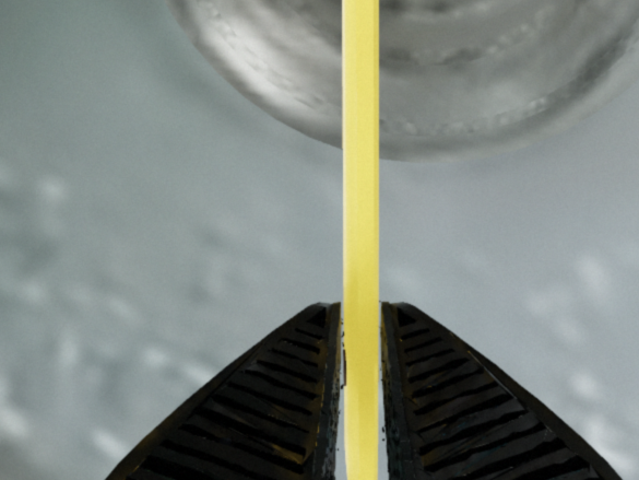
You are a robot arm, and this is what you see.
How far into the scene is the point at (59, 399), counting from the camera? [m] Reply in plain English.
Estimated at 0.211 meters.
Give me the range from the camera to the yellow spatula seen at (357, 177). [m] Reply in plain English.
0.132 meters from the camera.
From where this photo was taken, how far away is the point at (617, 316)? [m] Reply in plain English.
0.193 meters, roughly.
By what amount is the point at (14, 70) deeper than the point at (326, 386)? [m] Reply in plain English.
The gap is 0.068 meters.
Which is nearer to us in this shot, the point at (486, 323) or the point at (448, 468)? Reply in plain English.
The point at (448, 468) is closer.
